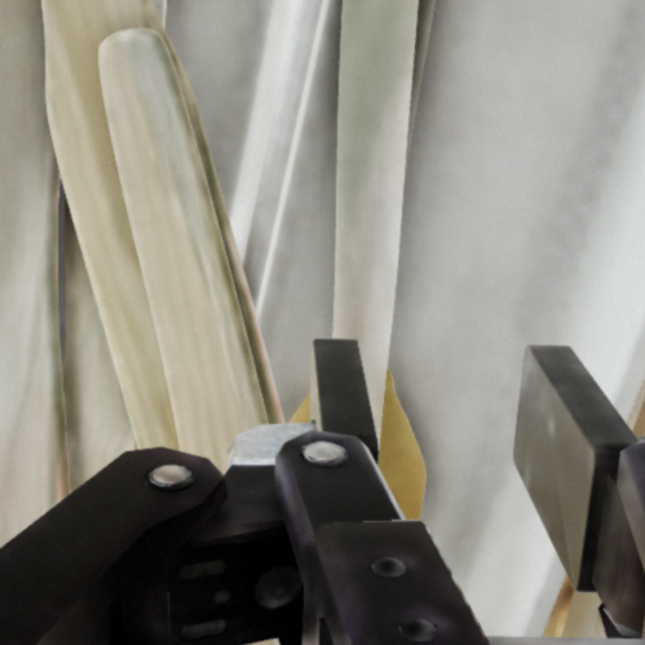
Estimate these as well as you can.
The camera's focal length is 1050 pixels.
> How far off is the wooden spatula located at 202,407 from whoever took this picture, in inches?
The z-distance from the camera to the wooden spatula located at 202,407 is 9.8 in.
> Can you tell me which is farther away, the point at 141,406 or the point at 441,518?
Ranking the point at 141,406 and the point at 441,518 by depth, the farther comes out as the point at 441,518.
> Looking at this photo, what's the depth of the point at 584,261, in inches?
In this image, the depth of the point at 584,261 is roughly 11.2 in.
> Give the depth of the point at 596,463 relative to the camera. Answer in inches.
The depth at the point at 596,463 is 5.4 in.
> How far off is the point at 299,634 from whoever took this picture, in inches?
The point at 299,634 lies at roughly 5.0 in from the camera.
